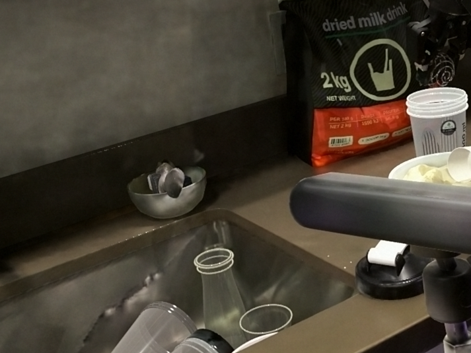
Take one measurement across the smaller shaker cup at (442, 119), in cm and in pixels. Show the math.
True span: about 8.1 cm
Endpoints: (411, 125), (465, 116)
Span in pixels = sqrt((465 - 411)^2 + (125 - 116)^2) = 55 px
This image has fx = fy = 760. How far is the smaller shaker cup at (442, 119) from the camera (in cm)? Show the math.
Depth = focal length * true span / span in pixels = 760 * 8.1 / 55 = 111.9 cm
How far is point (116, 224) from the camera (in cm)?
120.4
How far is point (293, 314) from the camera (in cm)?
112.5
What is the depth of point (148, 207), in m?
1.172
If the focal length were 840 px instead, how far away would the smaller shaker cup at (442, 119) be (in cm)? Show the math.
Depth = focal length * true span / span in pixels = 840 * 8.1 / 55 = 123.7 cm
